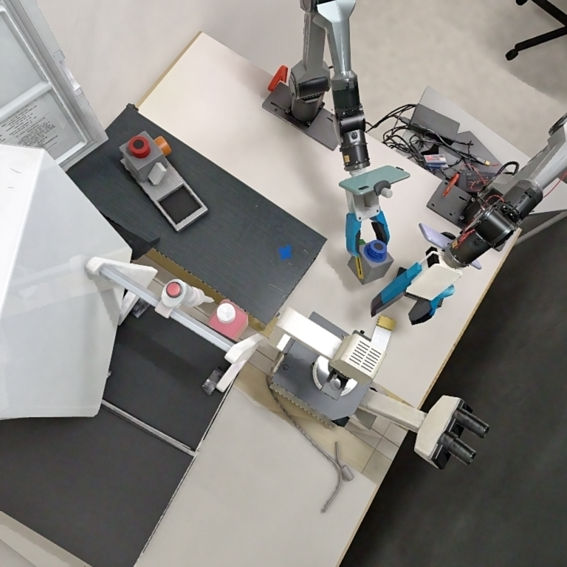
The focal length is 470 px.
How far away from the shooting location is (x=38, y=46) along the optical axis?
2.465 feet

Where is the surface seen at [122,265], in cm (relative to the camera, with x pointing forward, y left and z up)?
(83.2, 28.8, 3.2)

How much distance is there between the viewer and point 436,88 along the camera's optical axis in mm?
2291

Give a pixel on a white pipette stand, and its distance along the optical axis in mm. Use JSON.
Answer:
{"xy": [131, 281], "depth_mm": 766}

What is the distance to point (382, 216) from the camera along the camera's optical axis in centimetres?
110.7

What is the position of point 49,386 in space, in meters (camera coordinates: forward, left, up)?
(0.677, 0.339, -0.150)

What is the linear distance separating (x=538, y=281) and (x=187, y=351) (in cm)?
100.7

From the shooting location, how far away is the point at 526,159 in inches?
57.22

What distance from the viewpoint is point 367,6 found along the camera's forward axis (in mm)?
2378

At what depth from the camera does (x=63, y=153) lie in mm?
982

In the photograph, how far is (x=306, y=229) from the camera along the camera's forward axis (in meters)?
1.09

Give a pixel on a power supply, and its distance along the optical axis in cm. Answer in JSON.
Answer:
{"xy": [420, 116], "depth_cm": 141.2}

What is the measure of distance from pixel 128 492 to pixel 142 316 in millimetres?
352

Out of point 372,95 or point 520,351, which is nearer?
point 520,351

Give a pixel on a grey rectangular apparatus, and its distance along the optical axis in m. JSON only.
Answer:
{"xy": [179, 208], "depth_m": 1.067}

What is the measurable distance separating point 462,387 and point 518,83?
1.78 metres

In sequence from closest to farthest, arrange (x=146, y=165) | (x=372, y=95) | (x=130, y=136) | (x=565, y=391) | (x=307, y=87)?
(x=565, y=391), (x=146, y=165), (x=130, y=136), (x=307, y=87), (x=372, y=95)

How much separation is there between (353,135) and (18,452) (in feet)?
3.12

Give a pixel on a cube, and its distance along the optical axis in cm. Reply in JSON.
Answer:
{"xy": [371, 267], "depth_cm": 108.4}

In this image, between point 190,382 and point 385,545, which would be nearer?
point 190,382

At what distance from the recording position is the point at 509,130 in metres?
2.27

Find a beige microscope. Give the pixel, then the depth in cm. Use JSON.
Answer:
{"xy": [359, 365], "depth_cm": 73.0}
